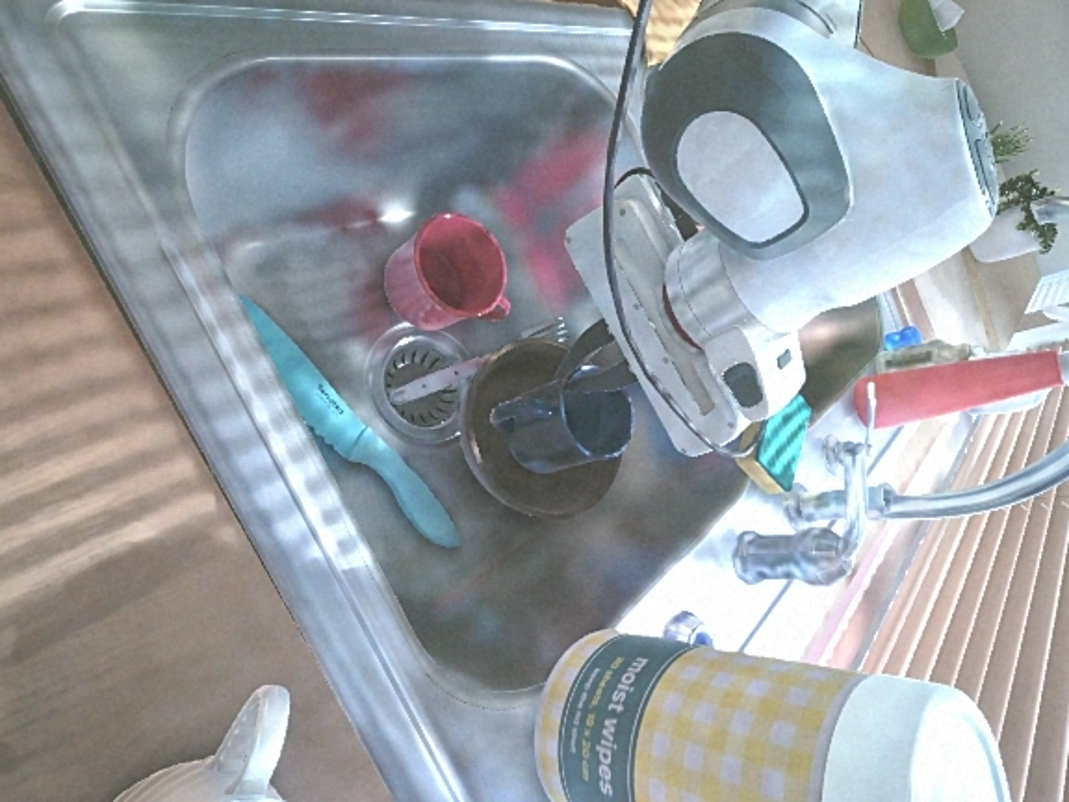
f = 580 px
Do you know how wide the red mug at (425, 290) is? Measure in centimeters. Number only. 11.0
Between the green container at (919, 17) and the blue knife at (357, 437), what's closest to the camera? blue knife
What depth would a depth sensor at the camera report for the sink drain strainer at (379, 394)? Measure in centimeters. Number only. 51.9
